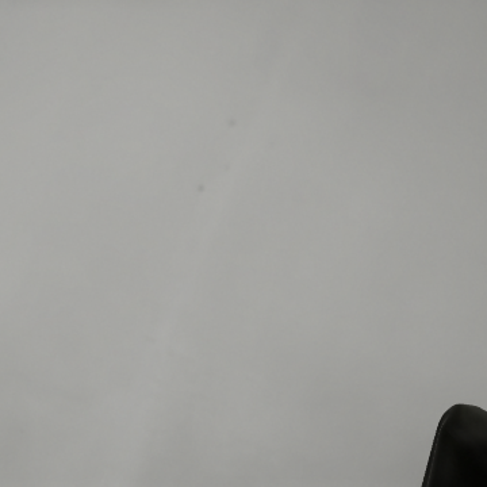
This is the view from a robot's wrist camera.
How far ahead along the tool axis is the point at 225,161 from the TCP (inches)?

~7.2 in

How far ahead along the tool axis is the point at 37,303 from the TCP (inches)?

~6.5 in

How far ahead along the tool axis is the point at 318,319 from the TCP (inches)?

~6.4 in

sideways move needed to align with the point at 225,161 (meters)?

right 0.033 m

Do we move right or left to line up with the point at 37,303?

left

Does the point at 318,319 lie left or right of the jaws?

right

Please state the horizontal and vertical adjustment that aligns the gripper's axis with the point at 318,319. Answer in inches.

right 2.4 in, then down 2.1 in

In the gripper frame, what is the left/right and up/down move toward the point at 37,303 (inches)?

left 1.0 in, then down 1.9 in

